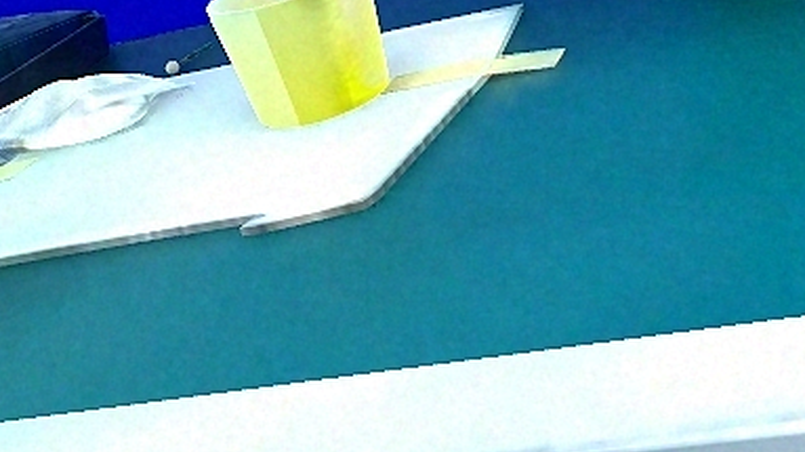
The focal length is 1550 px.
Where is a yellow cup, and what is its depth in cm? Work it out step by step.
Position in the image: (293, 47)
Endpoints: (233, 68), (378, 20)
Apparent span = sqrt((378 - 233)**2 + (68 - 20)**2) = 153 px
True span ~ 5.6 cm
Distance = focal length * true span / apparent span = 1550 * 5.6 / 153 = 56.7 cm
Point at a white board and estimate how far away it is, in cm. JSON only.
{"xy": [95, 204], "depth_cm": 55.0}
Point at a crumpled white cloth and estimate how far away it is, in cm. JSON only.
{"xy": [120, 97], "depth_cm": 65.1}
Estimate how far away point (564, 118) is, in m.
0.51
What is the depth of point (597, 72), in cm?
55.2
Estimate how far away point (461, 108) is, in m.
0.55
